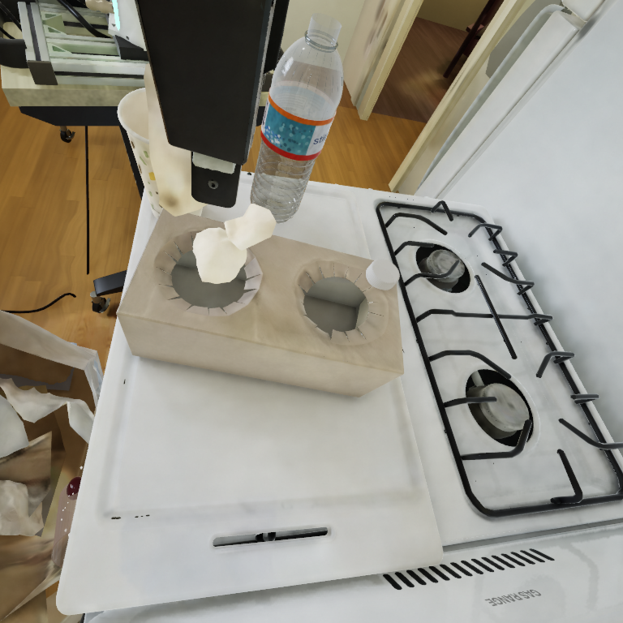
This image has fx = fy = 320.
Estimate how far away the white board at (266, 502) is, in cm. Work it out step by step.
Actual size ~ 29.4 cm
Opposite edges: (84, 464), (440, 539)
Size in the image = sqrt((440 - 84)**2 + (539 - 464)**2) = 364 px
Depth = focal length * actual size / size in the image = 320 * 29.4 / 364 = 25.8 cm
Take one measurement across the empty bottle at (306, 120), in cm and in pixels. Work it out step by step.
Actual size ~ 6.4 cm
Opposite edges: (265, 107), (329, 128)
Size in the image = sqrt((329 - 265)**2 + (128 - 107)**2) = 67 px
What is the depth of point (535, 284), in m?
0.555
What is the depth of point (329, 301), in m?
0.354
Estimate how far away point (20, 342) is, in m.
0.361
